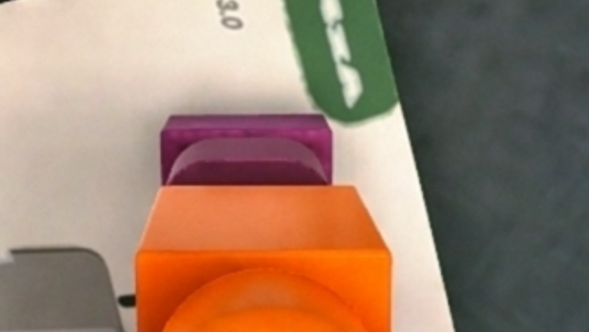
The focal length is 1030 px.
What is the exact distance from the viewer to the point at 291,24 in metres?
0.20

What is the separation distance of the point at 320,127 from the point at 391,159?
0.087 feet

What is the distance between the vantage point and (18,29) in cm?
20.0

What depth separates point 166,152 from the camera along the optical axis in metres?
0.19

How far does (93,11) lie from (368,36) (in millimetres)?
54

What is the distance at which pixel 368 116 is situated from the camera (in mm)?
206

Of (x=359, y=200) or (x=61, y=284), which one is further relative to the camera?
(x=61, y=284)

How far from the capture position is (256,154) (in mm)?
171

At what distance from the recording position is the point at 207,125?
0.19m

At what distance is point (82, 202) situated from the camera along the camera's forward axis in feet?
0.68

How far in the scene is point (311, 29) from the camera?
20.2 cm

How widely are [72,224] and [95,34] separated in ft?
0.13

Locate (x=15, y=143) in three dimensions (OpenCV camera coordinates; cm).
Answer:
(-5.5, -0.4, 20.4)

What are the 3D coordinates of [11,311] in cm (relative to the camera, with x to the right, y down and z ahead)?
(-5.8, 3.0, 21.1)

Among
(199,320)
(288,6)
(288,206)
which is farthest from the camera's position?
(288,6)

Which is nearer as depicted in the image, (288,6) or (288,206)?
(288,206)
